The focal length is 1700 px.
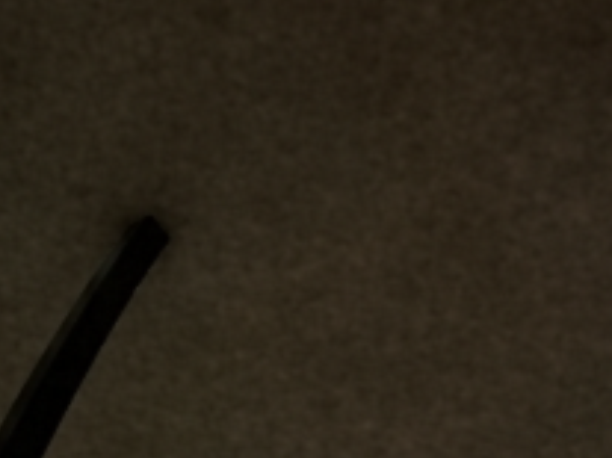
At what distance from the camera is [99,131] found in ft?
3.88

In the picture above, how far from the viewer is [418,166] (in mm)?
1181

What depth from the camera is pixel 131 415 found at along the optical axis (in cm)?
127.7

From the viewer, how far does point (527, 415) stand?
1.26 meters

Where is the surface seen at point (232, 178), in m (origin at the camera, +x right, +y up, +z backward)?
(-0.052, 0.035, -1.192)

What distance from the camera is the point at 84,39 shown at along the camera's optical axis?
1.15 meters

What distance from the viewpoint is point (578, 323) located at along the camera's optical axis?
122.4 cm

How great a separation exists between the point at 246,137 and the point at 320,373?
0.19 metres

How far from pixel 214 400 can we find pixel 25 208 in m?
0.20

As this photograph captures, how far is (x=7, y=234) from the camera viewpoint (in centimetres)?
122.0

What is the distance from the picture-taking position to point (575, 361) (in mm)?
1236

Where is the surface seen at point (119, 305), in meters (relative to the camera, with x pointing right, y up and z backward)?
(-0.123, -0.051, -1.120)

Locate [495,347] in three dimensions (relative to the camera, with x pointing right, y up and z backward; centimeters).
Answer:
(13.3, -8.4, -123.5)

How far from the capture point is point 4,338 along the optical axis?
1.26 m
